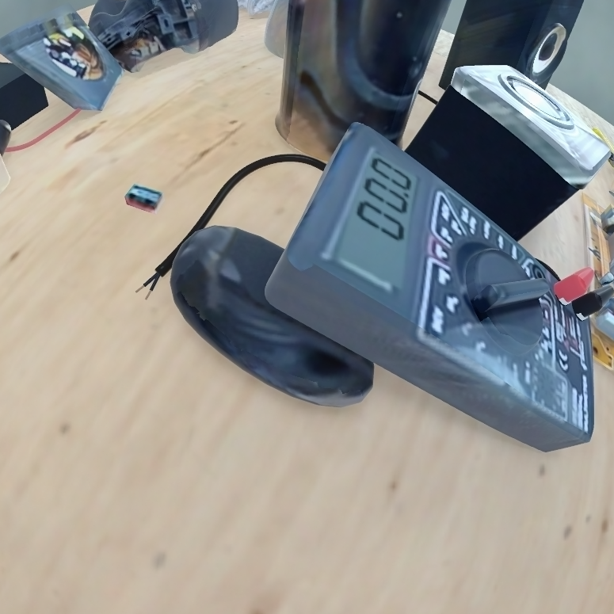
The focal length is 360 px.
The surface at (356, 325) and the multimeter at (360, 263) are 1.5 centimeters apart.
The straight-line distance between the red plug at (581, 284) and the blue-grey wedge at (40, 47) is 27.9 centimeters.
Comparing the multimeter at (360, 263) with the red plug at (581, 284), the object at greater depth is the red plug.
